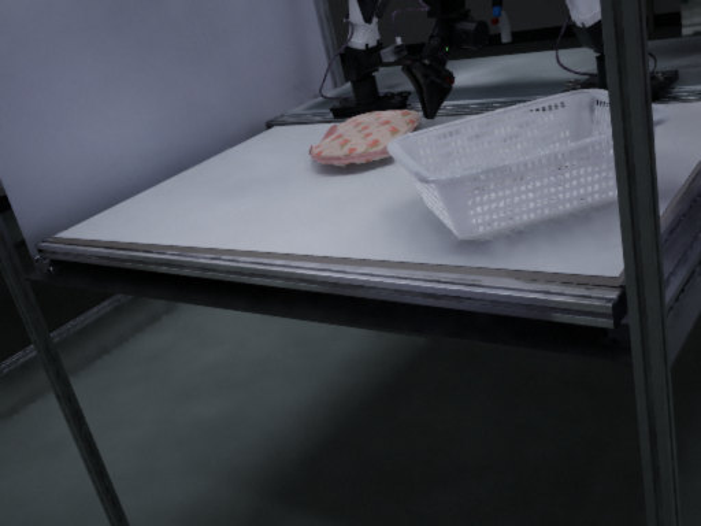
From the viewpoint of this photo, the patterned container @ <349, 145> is 1.50 m away.
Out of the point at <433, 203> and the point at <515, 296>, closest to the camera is the point at <515, 296>.
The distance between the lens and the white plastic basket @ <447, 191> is 1.02 m.
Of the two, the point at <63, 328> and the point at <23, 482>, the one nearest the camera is the point at <23, 482>.
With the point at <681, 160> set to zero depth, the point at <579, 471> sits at 0.55 m.
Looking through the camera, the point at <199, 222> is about 1.41 m away.
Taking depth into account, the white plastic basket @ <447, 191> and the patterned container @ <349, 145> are 0.51 m apart.
